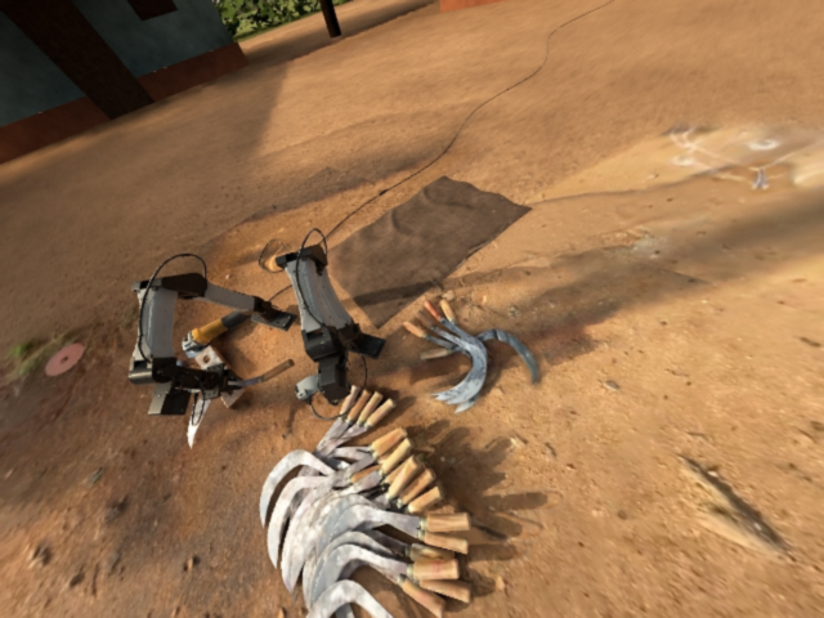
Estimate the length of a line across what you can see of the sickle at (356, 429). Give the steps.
Real span ~ 28.1 cm
Edge pixels: (319, 458), (394, 402)
Span in the image = sqrt((394 - 319)**2 + (458 - 402)**2) = 94 px
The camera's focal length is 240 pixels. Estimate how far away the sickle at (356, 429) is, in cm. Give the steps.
Depth = focal length * real span / span in the image = 240 * 28.1 / 94 = 71.7 cm
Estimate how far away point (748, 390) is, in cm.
64.5
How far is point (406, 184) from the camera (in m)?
1.575
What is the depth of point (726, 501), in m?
0.545
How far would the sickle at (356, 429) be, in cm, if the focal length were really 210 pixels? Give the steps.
Depth = focal length * real span / span in the image = 210 * 28.1 / 94 = 62.8 cm
